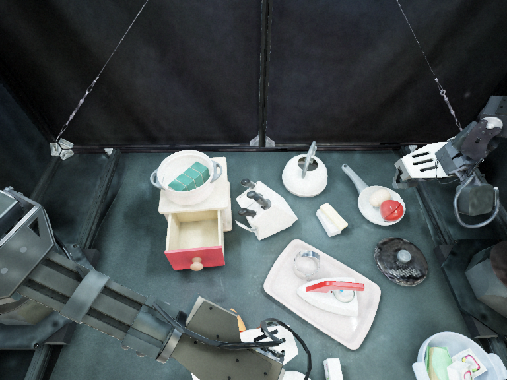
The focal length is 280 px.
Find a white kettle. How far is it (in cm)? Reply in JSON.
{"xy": [314, 175], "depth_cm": 72.6}
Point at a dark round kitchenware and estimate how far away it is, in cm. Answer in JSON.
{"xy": [402, 258], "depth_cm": 62.7}
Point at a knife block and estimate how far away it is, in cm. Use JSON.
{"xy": [280, 211], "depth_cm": 62.0}
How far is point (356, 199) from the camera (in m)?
0.757
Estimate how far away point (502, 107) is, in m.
0.385
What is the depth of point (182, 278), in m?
0.627
